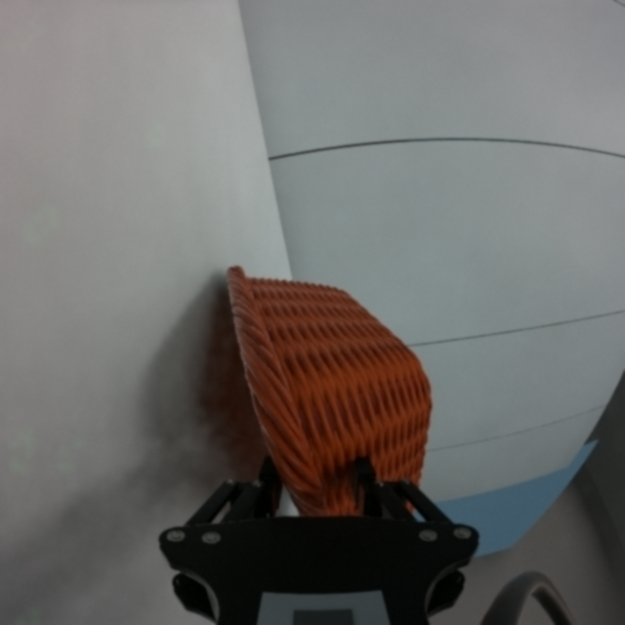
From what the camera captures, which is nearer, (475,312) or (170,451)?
(170,451)

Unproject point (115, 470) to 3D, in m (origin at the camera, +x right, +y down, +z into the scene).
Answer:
(-0.088, 0.071, 0.106)

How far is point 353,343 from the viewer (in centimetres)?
15.8

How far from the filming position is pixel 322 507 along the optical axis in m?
0.119

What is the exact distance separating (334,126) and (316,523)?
51.1cm

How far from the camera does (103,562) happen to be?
0.255ft

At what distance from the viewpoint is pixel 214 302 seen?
0.238 meters

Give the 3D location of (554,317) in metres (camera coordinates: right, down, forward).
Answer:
(0.570, 0.013, 0.571)

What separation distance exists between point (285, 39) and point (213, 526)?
0.582m

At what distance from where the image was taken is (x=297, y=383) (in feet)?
0.405

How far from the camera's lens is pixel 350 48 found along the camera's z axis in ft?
1.194

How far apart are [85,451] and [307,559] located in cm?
9.6

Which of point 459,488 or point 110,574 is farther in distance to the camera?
point 459,488

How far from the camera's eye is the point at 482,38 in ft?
1.049

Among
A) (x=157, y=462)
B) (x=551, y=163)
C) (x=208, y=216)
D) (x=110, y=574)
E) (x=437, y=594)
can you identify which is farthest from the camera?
(x=551, y=163)

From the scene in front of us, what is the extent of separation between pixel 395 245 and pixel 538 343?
45.4 cm

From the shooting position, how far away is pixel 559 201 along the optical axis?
44.6cm

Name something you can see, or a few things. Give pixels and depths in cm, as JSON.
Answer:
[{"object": "orange-brown basket", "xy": [371, 395], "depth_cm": 13.2}]
